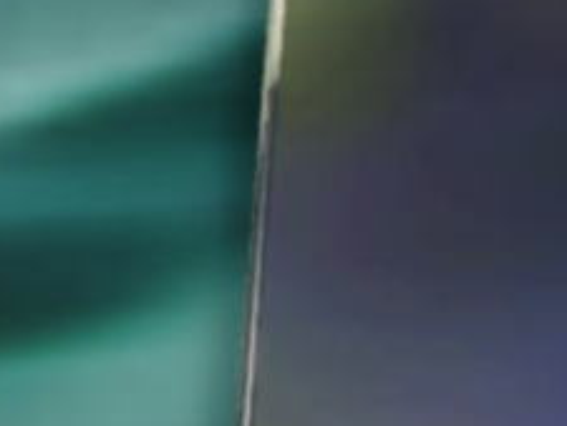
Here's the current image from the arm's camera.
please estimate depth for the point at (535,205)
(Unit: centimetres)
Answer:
22.3cm.
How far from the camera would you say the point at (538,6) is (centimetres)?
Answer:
24.8cm.
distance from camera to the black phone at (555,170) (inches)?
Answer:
8.9in.
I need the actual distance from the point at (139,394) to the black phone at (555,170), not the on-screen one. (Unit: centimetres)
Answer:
6.5cm.
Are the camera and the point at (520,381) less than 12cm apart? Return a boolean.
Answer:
False
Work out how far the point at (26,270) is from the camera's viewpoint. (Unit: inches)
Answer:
9.3in.
